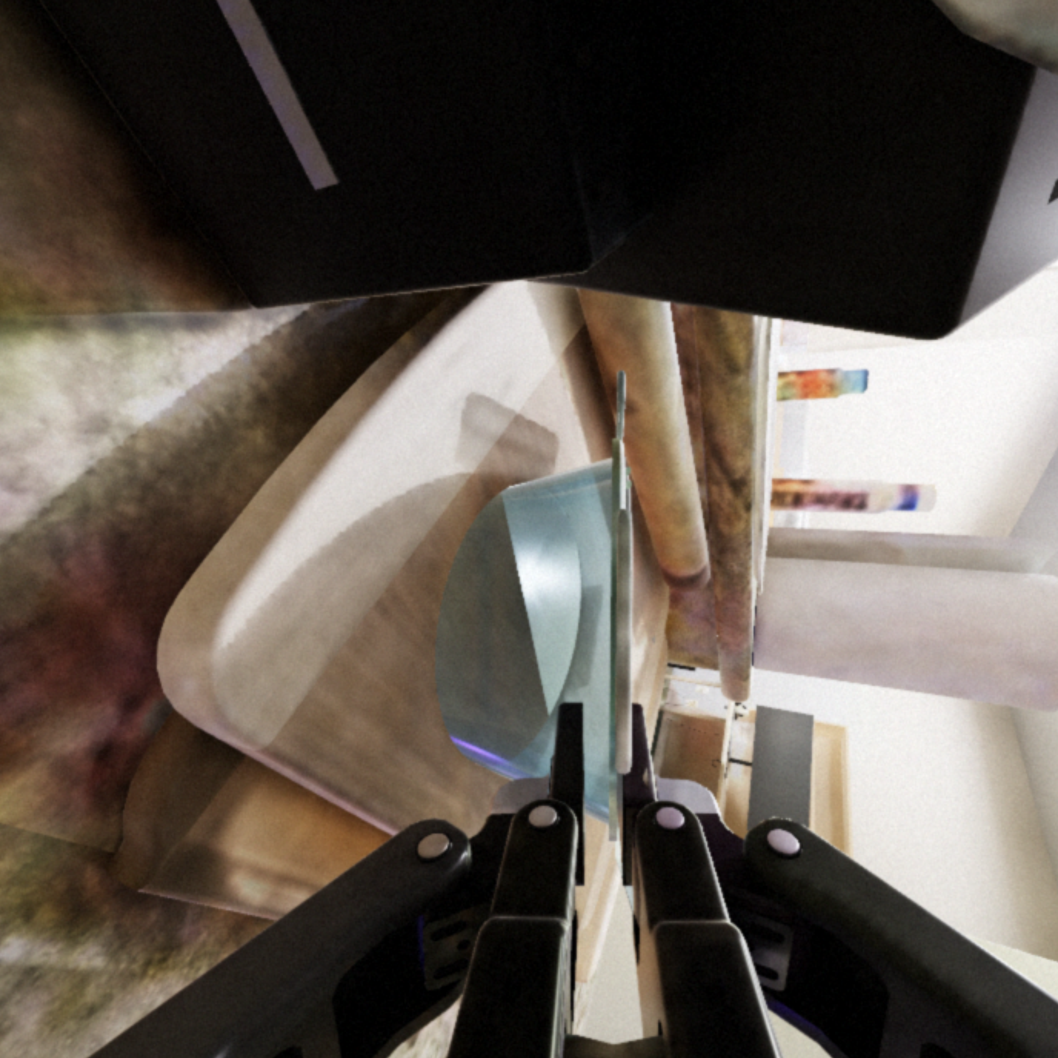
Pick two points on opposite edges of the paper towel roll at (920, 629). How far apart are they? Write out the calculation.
Physical size: about 16.4 cm
Opposite edges: (916, 692), (927, 533)
Apparent size = sqrt((927 - 916)^2 + (692 - 533)^2) = 159 px
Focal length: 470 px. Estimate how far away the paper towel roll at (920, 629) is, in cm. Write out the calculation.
Distance from the camera = focal length * physical size / apparent size = 470 * 16.4 / 159 = 48.5 cm
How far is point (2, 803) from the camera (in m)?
0.091
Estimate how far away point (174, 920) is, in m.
0.119
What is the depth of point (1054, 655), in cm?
42.2
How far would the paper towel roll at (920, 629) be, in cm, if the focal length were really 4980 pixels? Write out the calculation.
Distance from the camera = focal length * physical size / apparent size = 4980 * 16.4 / 159 = 513.7 cm
